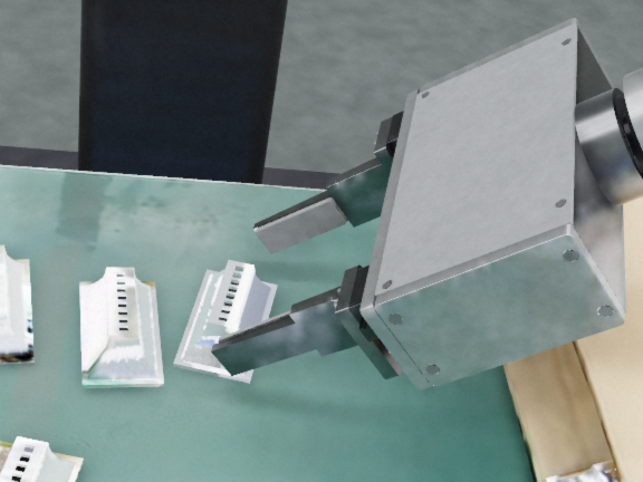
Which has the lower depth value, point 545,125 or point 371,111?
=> point 545,125
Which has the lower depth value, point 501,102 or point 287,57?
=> point 501,102
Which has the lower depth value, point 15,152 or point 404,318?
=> point 404,318
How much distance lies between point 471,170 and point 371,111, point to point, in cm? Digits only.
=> 155.9
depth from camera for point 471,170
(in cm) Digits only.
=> 47.7
